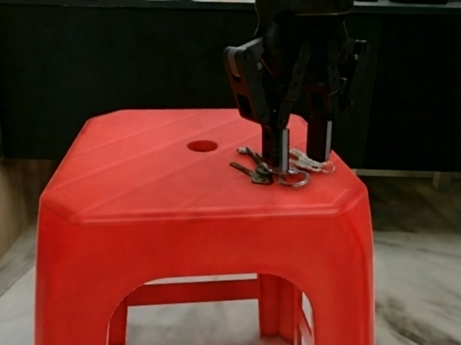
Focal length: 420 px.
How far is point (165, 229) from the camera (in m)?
0.32
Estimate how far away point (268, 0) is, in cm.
30.4
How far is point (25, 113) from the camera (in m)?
0.90
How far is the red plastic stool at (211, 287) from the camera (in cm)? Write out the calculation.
Real size ≈ 27.0 cm
Edges: (34, 287), (374, 287)
Apparent size = 374 − 34 = 340 px
Distance from the camera = focal length × real size / apparent size = 420 × 27.0 / 340 = 33.4 cm
